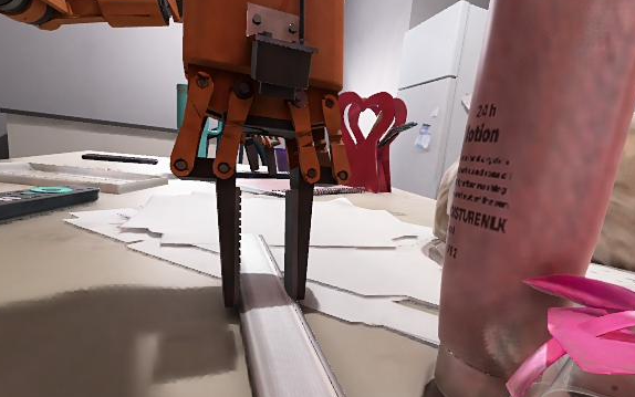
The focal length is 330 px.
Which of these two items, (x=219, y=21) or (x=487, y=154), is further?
(x=219, y=21)

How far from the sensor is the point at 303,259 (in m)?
0.189

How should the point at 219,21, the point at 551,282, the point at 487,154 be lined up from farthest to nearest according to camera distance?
the point at 219,21 > the point at 487,154 > the point at 551,282

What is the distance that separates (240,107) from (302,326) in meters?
0.115

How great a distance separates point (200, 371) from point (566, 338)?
130 millimetres

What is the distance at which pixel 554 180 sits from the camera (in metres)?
0.092

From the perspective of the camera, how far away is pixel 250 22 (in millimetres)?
174

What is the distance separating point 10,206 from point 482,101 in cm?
37.5

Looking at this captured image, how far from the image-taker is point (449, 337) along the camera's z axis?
120 millimetres

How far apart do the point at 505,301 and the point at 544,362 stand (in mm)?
44

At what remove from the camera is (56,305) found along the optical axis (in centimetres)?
18.1

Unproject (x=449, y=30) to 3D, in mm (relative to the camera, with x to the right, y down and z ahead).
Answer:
(726, -909, 1752)

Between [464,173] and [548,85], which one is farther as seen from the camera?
[464,173]

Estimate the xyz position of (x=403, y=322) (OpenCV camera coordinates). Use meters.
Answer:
(0.049, 0.071, 0.178)

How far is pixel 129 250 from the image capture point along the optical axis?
0.881 ft

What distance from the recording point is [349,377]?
0.438 ft

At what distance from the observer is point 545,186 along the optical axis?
9.4 cm
